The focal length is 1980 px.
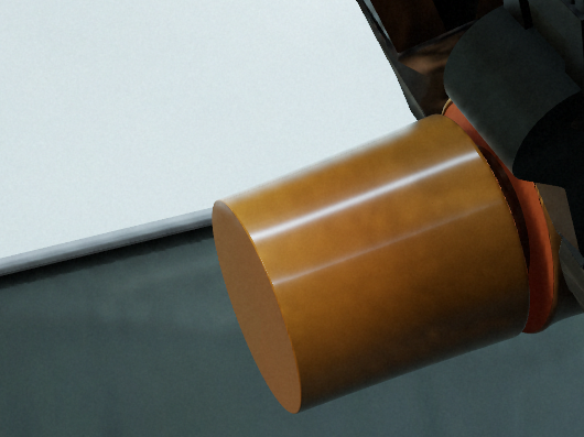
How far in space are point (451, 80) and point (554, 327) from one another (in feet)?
0.585

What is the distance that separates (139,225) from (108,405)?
44 millimetres

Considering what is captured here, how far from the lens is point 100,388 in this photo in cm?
42.2

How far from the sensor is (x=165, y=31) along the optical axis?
0.472 m

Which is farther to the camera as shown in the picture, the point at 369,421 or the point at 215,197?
the point at 215,197

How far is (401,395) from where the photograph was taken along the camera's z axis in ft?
1.365

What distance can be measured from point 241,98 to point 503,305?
16.5 cm

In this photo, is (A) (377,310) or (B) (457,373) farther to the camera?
(B) (457,373)

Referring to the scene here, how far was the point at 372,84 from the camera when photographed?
1.505ft

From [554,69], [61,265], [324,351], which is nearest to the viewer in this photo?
[554,69]

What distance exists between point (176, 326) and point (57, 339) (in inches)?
1.02

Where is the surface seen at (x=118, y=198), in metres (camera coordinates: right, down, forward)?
(-0.039, -0.004, 0.444)

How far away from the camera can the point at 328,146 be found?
449mm

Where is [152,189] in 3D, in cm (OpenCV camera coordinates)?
(-3.1, -0.6, 44.5)

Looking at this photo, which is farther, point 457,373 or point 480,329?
point 457,373

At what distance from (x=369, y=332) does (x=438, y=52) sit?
5.4 cm

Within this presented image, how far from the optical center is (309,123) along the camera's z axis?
1.486ft

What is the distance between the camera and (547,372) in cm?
41.7

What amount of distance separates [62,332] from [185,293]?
28mm

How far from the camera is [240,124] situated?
45.4 centimetres

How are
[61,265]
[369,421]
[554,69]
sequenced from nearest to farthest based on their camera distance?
[554,69]
[369,421]
[61,265]

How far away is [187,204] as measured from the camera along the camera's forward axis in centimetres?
44.2

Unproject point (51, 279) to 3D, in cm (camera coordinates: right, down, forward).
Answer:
(-5.3, 1.3, 43.9)
